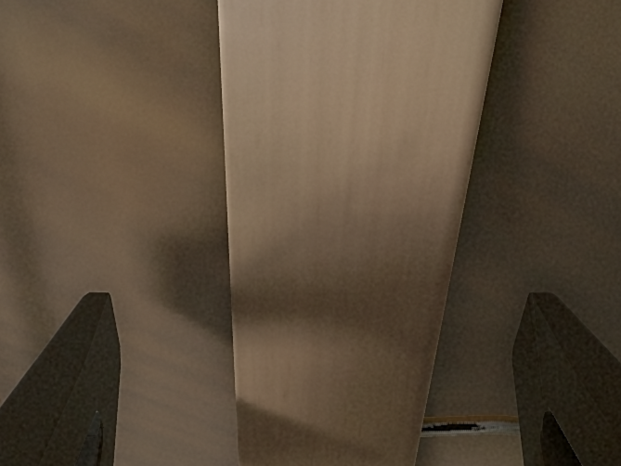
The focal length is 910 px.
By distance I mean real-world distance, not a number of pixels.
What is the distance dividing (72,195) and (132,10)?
30mm

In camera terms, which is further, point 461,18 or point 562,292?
point 562,292

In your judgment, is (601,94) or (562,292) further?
(562,292)

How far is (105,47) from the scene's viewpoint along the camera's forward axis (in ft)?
0.340

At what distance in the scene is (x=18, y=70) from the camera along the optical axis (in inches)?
4.16

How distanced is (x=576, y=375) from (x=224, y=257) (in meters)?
0.051

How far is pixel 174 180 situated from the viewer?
11.8 centimetres

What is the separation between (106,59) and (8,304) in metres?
0.048

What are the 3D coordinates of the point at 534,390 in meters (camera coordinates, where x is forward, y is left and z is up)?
(0.118, -0.028, -0.020)

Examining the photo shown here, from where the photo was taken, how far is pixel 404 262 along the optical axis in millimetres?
111

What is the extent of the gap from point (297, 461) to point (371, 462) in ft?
0.038

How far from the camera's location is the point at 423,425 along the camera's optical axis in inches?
5.68

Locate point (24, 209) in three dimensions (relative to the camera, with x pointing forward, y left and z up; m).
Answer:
(0.121, 0.039, 0.003)

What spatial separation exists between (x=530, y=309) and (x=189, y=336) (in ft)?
0.171

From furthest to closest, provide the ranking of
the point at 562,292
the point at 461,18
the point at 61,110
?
1. the point at 562,292
2. the point at 61,110
3. the point at 461,18

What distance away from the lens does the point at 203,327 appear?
140mm

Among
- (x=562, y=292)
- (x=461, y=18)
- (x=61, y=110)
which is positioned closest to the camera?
(x=461, y=18)

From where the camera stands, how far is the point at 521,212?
124 mm

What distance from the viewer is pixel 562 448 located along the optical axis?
0.115m

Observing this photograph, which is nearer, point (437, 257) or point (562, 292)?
point (437, 257)

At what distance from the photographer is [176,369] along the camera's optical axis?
0.147 meters

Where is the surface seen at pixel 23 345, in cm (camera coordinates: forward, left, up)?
(14.2, 4.5, -1.8)

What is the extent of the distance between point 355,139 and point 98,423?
48 millimetres
